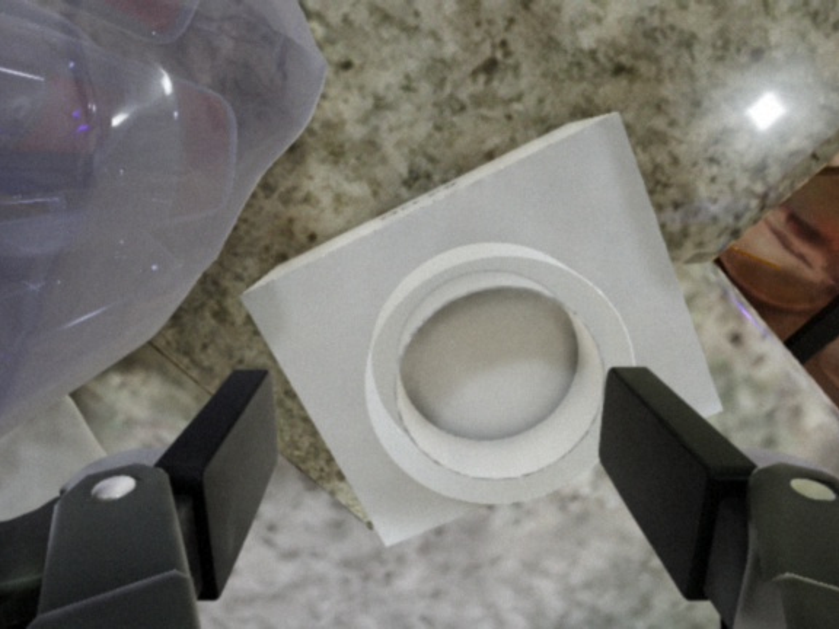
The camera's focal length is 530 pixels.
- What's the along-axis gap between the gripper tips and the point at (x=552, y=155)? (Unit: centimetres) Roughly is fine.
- Ignoring sideways offset, the point at (x=552, y=155) is ahead of the fingertips along the tool axis by 10 cm.
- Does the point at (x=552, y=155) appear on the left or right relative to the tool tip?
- The side of the gripper that the point at (x=552, y=155) is on is the right.
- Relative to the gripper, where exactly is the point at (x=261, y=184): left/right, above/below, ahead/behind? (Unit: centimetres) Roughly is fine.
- Using the gripper's own axes, the move from the fingertips to the point at (x=261, y=184) is 8 cm to the left, 4 cm up and 17 cm forward.
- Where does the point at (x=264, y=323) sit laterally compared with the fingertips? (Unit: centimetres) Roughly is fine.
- To be in line with the point at (x=264, y=323), the fingertips should slide 7 cm to the left.
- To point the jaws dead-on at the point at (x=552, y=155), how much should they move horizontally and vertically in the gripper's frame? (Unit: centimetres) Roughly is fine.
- In the end effector's frame, pointing the fingers straight at the point at (x=552, y=155) calls for a shift of 5 cm to the right and 5 cm up.
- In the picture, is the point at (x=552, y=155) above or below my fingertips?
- The point at (x=552, y=155) appears above the fingertips in the picture.
